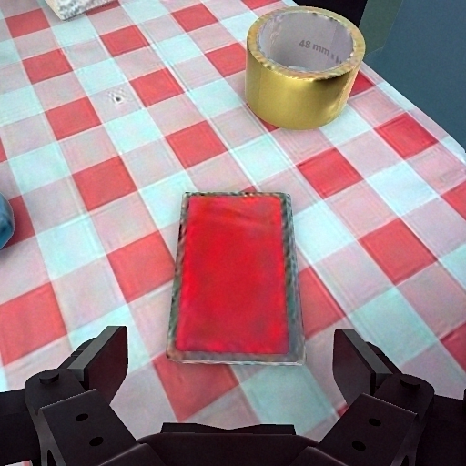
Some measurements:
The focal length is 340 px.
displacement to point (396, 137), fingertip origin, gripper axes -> Right by 14.1 cm, then up by 11.1 cm, then forward by 15.9 cm
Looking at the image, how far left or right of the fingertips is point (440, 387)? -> Right by 12.4 cm
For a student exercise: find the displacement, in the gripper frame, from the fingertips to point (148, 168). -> Left by 6.8 cm, then up by 8.4 cm, then forward by 13.9 cm
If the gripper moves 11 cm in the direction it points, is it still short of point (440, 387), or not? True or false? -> False
